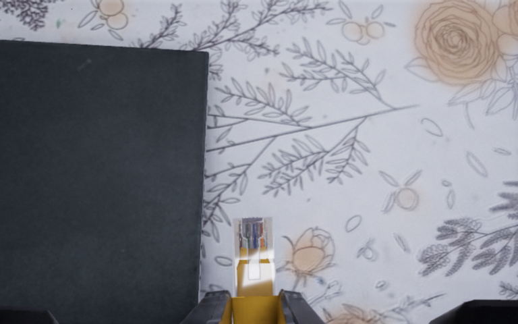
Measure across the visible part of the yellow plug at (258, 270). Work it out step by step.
Actual span ≈ 1.2 cm
Edges: (232, 270), (275, 270)
Span in pixels = 275 - 232 = 43 px
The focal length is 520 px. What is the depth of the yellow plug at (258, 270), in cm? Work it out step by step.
Distance = focal length × actual span / span in pixels = 520 × 1.2 / 43 = 14.5 cm
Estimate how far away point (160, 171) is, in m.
0.182
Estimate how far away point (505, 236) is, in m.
0.216
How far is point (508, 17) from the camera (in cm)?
23.7
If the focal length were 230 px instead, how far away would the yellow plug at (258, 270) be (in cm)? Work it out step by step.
Distance = focal length × actual span / span in pixels = 230 × 1.2 / 43 = 6.4 cm
